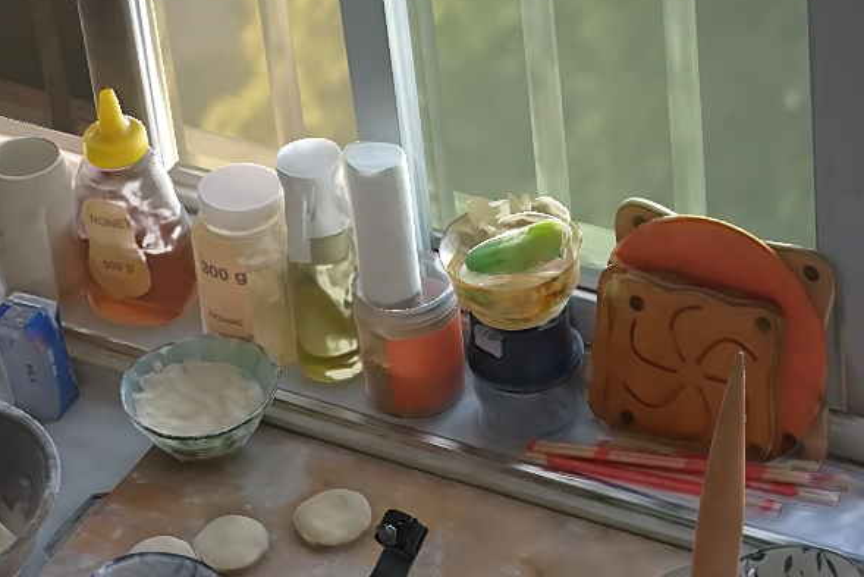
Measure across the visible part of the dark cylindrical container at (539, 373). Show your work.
Real span ~ 8.7 cm
Edges: (472, 378), (582, 370)
Apparent span = sqrt((582 - 472)**2 + (378 - 370)**2) = 110 px
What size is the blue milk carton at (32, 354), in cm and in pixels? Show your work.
Real span ~ 11.3 cm
Edges: (17, 292), (49, 421)
Apparent span = sqrt((49 - 17)**2 + (421 - 292)**2) = 133 px
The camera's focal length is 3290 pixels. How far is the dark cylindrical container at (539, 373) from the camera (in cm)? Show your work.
Distance from the camera = focal length * real span / apparent span = 3290 * 8.7 / 110 = 260.2 cm
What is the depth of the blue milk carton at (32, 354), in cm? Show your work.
Distance from the camera = focal length * real span / apparent span = 3290 * 11.3 / 133 = 279.5 cm
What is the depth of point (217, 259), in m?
2.675
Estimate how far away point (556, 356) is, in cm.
257.4
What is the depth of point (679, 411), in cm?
256.8
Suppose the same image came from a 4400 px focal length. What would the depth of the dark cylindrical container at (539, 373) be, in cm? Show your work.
Distance from the camera = focal length * real span / apparent span = 4400 * 8.7 / 110 = 348.0 cm
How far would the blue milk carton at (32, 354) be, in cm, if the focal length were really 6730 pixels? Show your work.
Distance from the camera = focal length * real span / apparent span = 6730 * 11.3 / 133 = 571.8 cm
